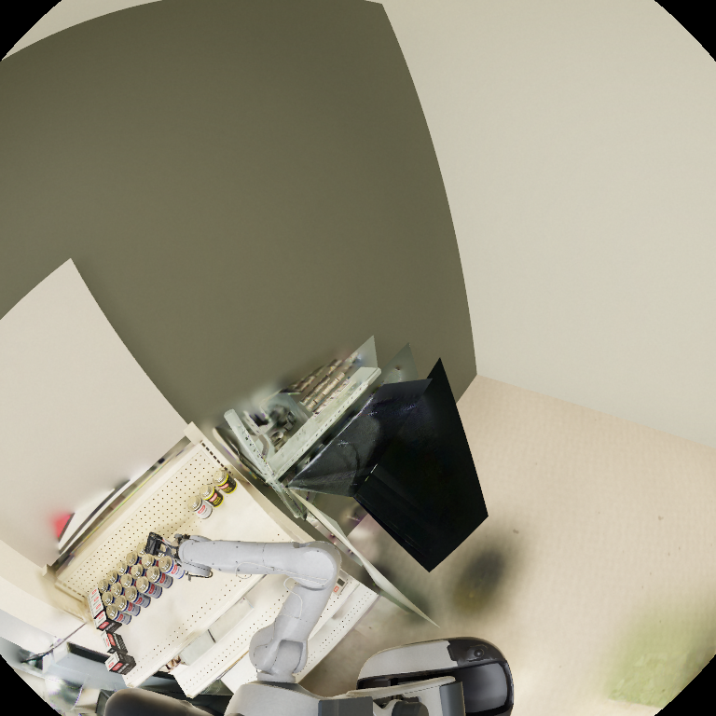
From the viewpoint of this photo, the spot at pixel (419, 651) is 101.6 centimeters away.
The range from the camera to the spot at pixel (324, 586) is 57.3 centimeters.
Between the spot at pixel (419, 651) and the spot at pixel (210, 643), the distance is 91.8 centimeters.
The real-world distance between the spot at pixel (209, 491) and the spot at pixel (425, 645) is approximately 120.2 centimeters.
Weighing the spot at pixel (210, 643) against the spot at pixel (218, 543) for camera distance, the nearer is the spot at pixel (218, 543).
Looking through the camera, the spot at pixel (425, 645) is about 103.7 centimeters away.
